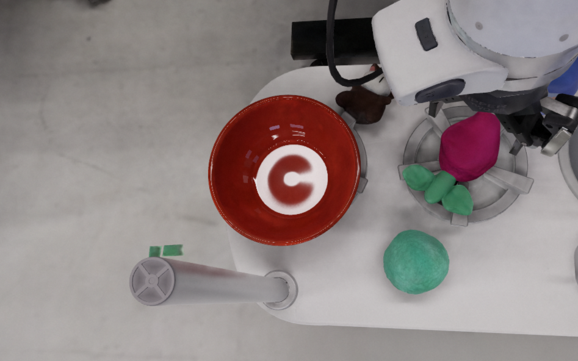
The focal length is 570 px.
For this image, is the green ball at pixel column 429, row 262 less than 100 centimeters away from the camera? True or false?
true
How far is the beetroot plushy at pixel column 476, row 150 from me, looking through this camera (cm)? Digits only.
56.4
How far into the scene is the surface at column 375, row 205, counting from the camera (cm)? Digits only.
63.2
